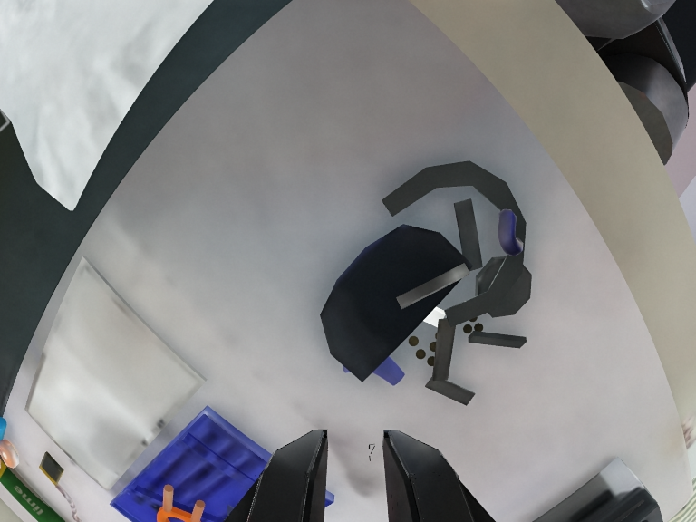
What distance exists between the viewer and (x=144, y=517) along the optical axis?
0.508 feet

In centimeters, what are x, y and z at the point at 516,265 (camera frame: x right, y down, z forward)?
(5.6, 0.2, 11.0)

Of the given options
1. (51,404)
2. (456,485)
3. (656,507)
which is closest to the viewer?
(456,485)

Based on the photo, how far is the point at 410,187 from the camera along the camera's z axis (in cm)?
10.6

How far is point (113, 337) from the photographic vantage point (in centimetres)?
12.6

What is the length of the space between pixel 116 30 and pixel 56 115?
0.144ft

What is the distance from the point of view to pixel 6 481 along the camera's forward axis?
0.15m

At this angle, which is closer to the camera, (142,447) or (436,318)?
(436,318)

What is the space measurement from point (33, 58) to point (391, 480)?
0.21m

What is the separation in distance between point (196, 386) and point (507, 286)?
0.12 m

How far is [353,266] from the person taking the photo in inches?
4.30

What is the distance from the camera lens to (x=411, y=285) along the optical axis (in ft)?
0.36

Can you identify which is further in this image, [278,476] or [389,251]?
[389,251]

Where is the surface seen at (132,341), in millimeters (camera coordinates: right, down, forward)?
(-88, 33, 126)

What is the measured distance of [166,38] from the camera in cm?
10.1

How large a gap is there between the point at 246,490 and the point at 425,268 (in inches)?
5.23

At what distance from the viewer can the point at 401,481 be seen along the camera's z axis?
0.05 m

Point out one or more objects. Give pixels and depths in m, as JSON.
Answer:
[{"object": "flat whitish tray", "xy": [136, 378], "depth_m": 0.130}, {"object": "small curved hook", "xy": [505, 237], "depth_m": 0.100}, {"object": "thin grey strip", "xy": [416, 294], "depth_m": 0.103}]
